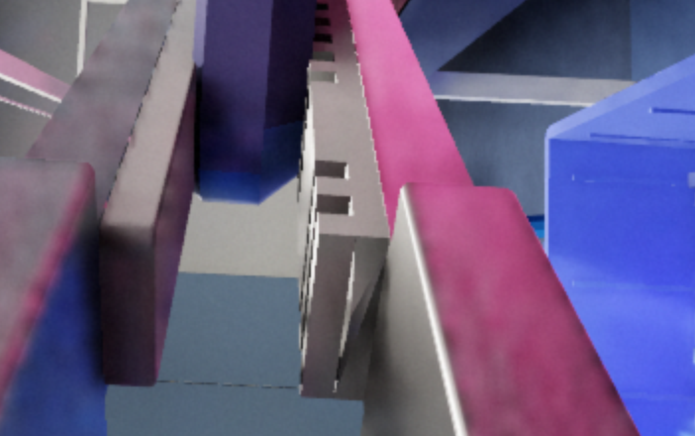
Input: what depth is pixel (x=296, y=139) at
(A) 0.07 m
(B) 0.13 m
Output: A
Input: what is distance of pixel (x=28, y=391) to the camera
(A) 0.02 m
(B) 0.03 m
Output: B
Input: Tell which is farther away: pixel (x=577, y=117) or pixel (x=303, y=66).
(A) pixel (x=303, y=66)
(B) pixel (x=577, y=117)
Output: B
